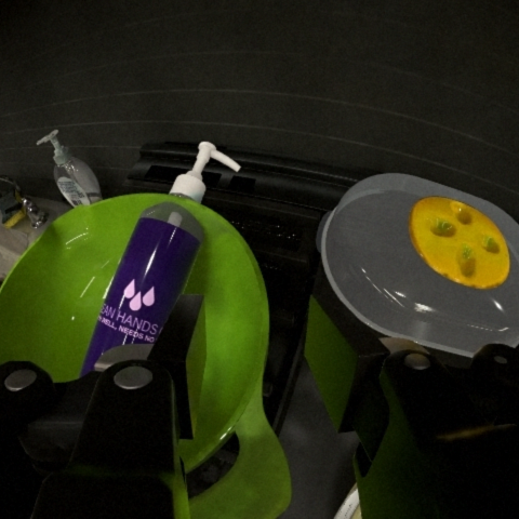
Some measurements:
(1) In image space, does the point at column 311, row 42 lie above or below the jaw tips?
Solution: Above
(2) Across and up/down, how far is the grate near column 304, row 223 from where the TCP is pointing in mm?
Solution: Right by 67 mm / up by 11 mm
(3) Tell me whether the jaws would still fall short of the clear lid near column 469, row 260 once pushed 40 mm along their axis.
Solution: Yes
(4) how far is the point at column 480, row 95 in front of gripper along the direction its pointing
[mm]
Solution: About 128 mm
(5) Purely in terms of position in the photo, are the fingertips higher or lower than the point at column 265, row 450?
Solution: Higher
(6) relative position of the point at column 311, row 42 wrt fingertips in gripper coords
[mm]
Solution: Right by 70 mm / up by 194 mm / forward by 178 mm
